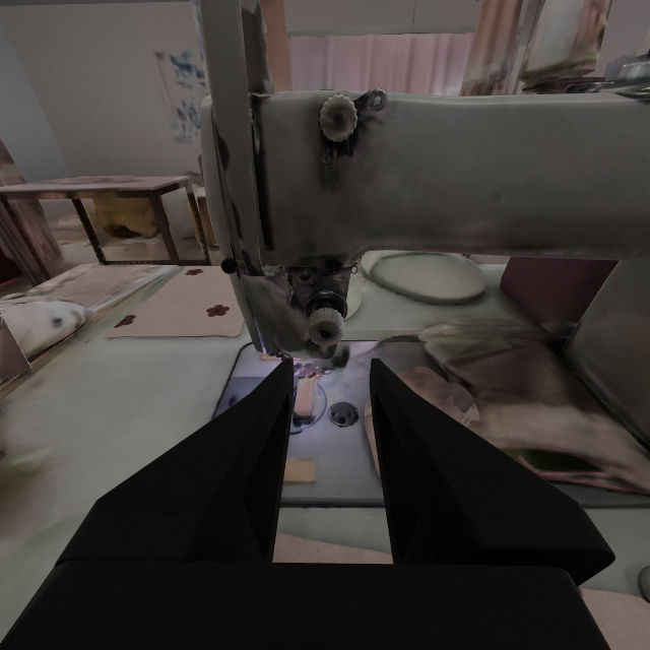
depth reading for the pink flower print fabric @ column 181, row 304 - 16in
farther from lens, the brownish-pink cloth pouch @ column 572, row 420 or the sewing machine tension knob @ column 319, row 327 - the brownish-pink cloth pouch
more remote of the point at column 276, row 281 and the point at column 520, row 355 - the point at column 520, row 355
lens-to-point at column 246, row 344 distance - 13in
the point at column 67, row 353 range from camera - 12in
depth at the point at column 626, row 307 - 9in
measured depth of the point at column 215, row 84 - 3in
